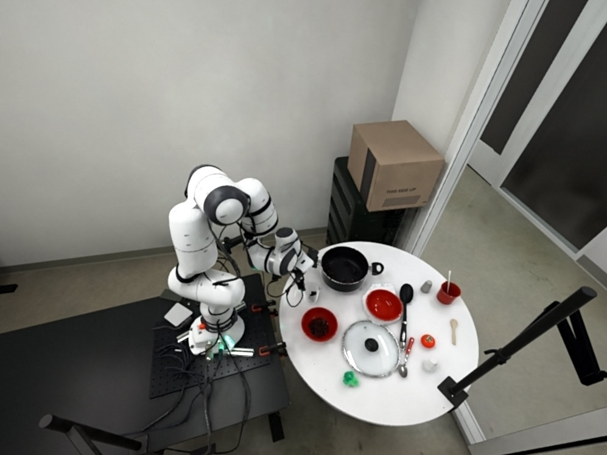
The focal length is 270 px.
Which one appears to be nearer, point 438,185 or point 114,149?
point 438,185

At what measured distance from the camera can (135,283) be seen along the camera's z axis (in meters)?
2.216

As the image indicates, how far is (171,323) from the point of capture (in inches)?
44.60

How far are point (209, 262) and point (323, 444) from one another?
1.393 meters

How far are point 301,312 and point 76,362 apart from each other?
95.3cm

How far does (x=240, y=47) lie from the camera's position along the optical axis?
58.26 inches

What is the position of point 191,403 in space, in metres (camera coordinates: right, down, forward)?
(-0.395, 0.619, 0.898)

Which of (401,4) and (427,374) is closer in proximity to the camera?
(427,374)

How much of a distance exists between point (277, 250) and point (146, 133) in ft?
4.449

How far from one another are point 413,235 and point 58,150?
2.368 metres

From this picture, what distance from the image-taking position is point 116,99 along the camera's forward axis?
1.528m

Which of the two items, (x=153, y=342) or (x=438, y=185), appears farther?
(x=438, y=185)

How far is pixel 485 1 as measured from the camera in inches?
43.72

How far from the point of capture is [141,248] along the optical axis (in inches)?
92.61

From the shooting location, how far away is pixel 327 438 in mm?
1493

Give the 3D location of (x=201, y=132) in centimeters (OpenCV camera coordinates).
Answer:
(-68.3, -62.0, 175.2)

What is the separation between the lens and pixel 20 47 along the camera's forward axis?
4.249 feet
